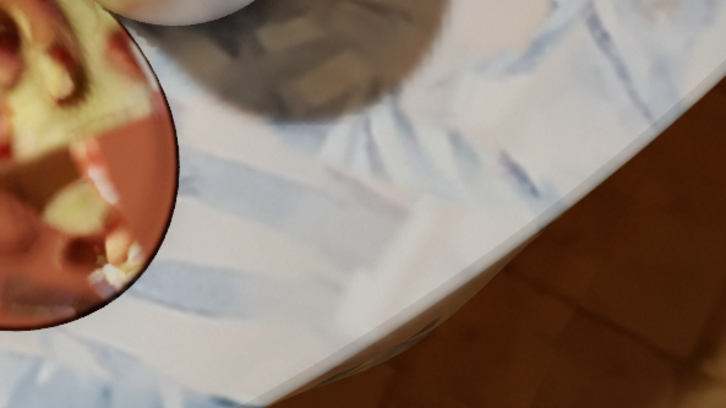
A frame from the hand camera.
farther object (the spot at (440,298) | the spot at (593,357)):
the spot at (593,357)
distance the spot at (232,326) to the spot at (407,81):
0.076 m
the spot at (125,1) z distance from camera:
0.335 m
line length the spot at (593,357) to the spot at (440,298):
0.807 m
